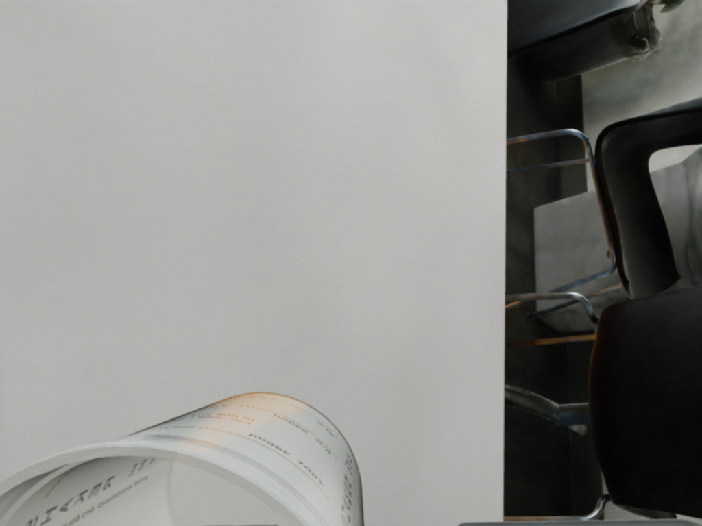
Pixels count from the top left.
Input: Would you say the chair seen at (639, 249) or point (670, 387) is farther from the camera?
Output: the chair seen at (639, 249)
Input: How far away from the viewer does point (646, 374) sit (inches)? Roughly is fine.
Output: ~52 inches
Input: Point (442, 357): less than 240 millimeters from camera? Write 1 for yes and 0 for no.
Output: 0
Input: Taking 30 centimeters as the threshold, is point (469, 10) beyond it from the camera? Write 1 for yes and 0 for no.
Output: 1
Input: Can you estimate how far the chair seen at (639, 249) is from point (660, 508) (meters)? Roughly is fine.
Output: ~0.81 meters
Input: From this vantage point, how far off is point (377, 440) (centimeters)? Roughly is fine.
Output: ~41 centimeters
